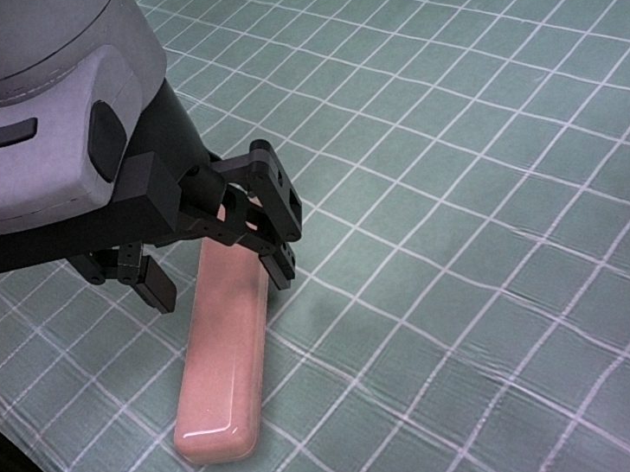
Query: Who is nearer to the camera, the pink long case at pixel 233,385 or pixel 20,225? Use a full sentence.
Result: In the depth comparison of the pink long case at pixel 233,385 and pixel 20,225, the closer one is pixel 20,225.
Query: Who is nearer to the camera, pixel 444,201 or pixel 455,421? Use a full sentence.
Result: In the depth comparison of pixel 444,201 and pixel 455,421, the closer one is pixel 455,421.
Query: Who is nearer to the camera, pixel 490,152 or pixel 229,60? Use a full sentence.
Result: In the depth comparison of pixel 490,152 and pixel 229,60, the closer one is pixel 490,152.
